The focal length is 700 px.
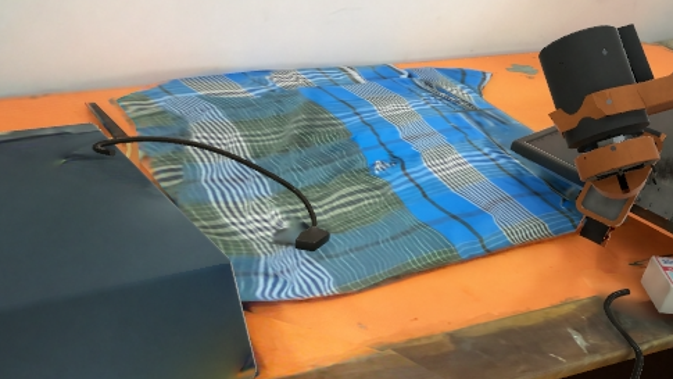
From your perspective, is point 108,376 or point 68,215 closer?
point 108,376

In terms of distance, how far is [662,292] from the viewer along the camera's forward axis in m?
0.73

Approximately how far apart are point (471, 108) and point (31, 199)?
2.324ft

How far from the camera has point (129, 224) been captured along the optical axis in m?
0.57

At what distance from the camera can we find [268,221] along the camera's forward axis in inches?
30.42

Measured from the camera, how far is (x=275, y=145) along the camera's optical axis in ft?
3.03

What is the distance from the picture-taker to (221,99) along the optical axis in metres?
1.02

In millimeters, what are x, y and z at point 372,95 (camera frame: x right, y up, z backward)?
(56, 148, -1100)

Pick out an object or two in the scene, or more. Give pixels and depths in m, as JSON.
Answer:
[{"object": "dark blue box", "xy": [43, 246], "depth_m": 0.527}]

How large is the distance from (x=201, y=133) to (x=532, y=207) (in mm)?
429

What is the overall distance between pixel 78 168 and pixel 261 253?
0.20m

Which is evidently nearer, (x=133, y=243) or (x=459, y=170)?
(x=133, y=243)

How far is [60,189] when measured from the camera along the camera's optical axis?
1.972 feet

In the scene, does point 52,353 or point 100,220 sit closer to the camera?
point 52,353

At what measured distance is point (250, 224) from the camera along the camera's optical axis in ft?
2.50

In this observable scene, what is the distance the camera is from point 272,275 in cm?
69.1

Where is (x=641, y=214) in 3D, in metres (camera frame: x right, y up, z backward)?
(0.321, -0.026, -0.769)

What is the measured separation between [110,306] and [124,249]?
5.2 cm
